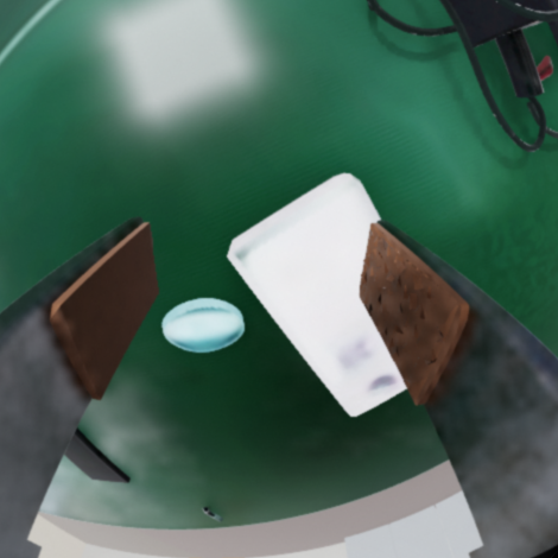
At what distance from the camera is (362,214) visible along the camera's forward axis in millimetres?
134

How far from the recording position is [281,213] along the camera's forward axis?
140mm

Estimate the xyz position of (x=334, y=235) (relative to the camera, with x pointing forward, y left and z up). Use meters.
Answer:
(0.138, -0.027, 0.021)

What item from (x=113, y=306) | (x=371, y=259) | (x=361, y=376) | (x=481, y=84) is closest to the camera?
(x=113, y=306)

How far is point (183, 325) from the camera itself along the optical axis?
181mm

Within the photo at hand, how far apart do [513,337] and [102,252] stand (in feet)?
0.259

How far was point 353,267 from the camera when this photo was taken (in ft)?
0.475

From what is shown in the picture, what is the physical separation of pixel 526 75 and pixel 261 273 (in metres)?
0.202

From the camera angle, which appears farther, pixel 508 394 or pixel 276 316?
pixel 276 316

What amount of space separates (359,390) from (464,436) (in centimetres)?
14.9

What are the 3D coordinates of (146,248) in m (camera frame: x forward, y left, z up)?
(0.077, 0.038, 0.008)

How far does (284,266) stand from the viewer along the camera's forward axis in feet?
0.468

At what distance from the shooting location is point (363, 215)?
0.441 ft

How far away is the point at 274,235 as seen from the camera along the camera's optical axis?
0.449 feet

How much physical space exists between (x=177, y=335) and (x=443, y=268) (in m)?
0.170

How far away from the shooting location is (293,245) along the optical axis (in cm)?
13.9

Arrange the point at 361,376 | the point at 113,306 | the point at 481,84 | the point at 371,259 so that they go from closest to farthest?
the point at 113,306 < the point at 371,259 < the point at 481,84 < the point at 361,376

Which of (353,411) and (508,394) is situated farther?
(353,411)

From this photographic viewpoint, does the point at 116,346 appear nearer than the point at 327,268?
Yes

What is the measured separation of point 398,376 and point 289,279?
0.105 meters

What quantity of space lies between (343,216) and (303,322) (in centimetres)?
6.0

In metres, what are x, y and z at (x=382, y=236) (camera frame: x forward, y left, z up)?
(0.075, -0.028, 0.011)

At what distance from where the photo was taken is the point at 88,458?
0.823 feet
